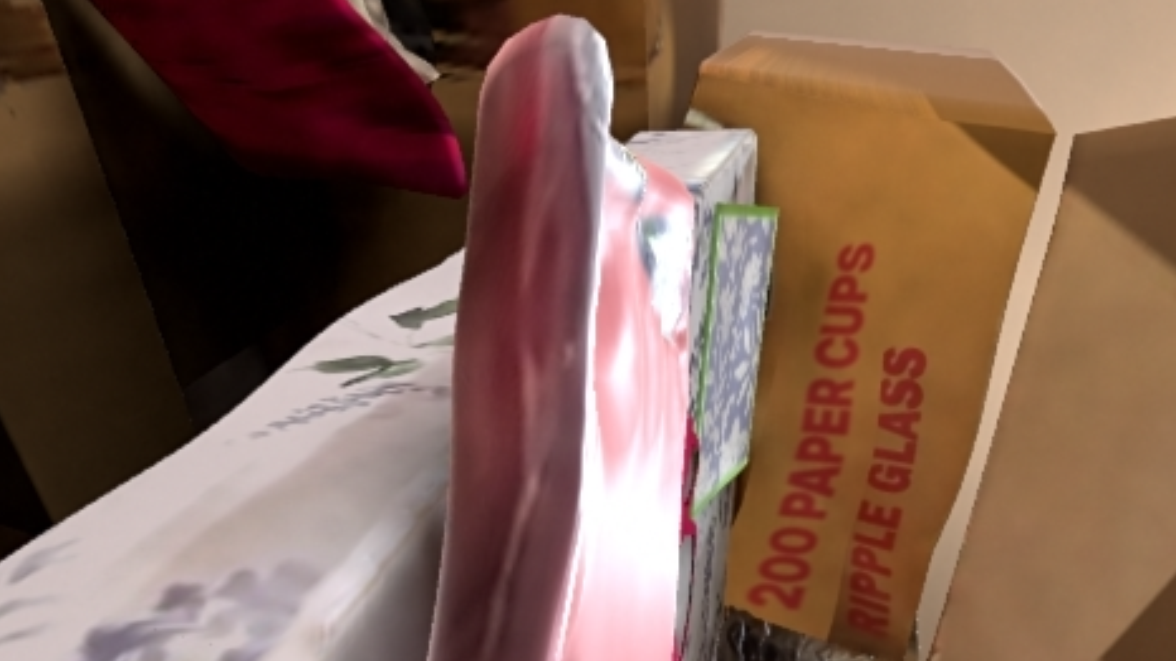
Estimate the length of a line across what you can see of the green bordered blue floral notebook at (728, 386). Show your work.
Real span ~ 20.8 cm
Opposite edges: (718, 491), (746, 204)
Span in pixels = sqrt((746 - 718)**2 + (491 - 204)**2) = 288 px
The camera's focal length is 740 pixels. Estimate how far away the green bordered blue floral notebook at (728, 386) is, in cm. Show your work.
Depth = focal length * real span / span in pixels = 740 * 20.8 / 288 = 53.4 cm
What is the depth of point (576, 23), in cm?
11.3
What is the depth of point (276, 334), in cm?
107.5
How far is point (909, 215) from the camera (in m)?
0.56
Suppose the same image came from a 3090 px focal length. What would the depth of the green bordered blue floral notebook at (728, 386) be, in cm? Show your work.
Depth = focal length * real span / span in pixels = 3090 * 20.8 / 288 = 223.2 cm
